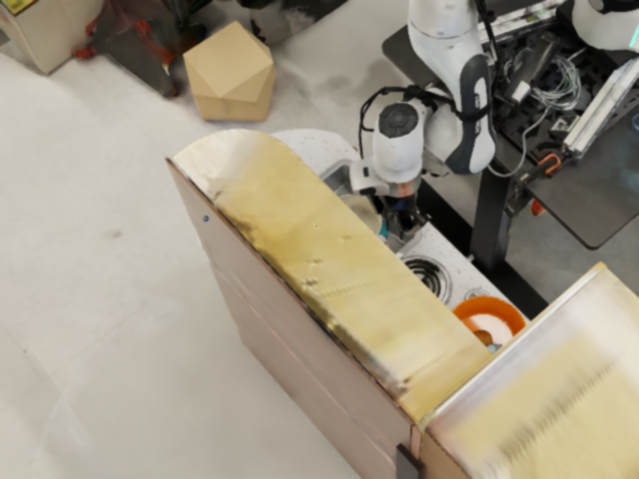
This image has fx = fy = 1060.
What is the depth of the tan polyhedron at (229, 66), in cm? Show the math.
Actual size ≈ 25.5 cm
Edges: (220, 30), (243, 120)
Size in the image = √((243 - 220)² + (120 - 30)²) = 93 px
Depth = focal length × actual size / size in the image = 1060 × 25.5 / 93 = 290.6 cm
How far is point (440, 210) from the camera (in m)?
2.780
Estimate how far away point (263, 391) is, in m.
2.648
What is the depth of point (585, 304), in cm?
162.8
